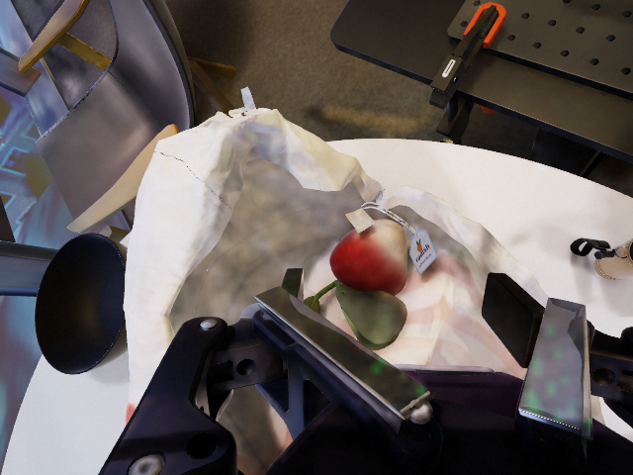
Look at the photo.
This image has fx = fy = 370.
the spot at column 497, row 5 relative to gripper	right: 13.8 cm; up: 17.5 cm; forward: 26.2 cm
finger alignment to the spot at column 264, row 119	left: 7.1 cm; up: 7.0 cm
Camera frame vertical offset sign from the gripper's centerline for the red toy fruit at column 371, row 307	down
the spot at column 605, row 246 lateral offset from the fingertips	right: 14.7 cm
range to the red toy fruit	34.1 cm
